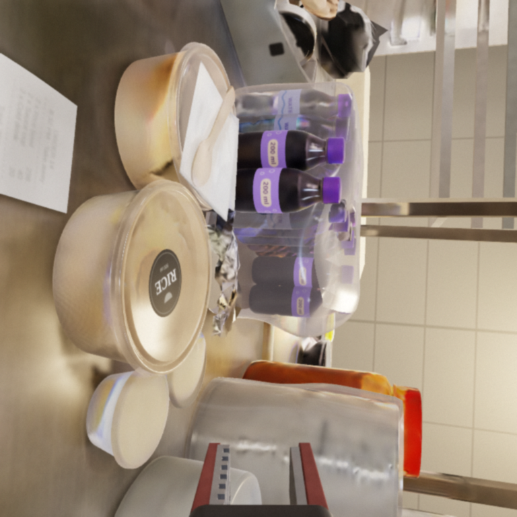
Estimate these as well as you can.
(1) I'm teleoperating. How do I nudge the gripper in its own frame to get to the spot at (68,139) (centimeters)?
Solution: left 13.0 centimeters, then up 11.4 centimeters, then forward 18.3 centimeters
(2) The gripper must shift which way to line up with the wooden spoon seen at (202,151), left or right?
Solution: left
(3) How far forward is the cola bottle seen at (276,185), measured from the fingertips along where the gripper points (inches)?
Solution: 13.5 inches
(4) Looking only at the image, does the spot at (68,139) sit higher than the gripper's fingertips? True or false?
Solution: true
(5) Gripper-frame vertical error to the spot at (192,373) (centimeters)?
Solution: down 10.6 centimeters
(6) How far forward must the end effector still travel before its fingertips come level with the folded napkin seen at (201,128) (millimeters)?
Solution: 257 millimeters
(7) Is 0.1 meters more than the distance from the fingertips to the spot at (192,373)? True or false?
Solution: false
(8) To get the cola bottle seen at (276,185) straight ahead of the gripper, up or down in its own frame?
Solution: up
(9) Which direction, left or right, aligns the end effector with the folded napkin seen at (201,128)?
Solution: left
